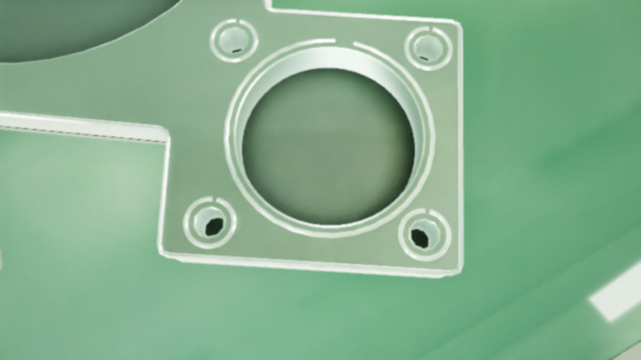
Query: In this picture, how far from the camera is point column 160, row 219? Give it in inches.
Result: 3.2
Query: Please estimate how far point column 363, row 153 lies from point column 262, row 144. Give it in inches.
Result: 0.7
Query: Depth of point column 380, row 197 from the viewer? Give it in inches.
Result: 3.6
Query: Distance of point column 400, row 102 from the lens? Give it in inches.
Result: 3.7
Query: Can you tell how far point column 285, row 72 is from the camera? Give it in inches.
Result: 3.7
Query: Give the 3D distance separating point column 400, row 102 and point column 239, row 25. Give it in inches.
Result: 1.2
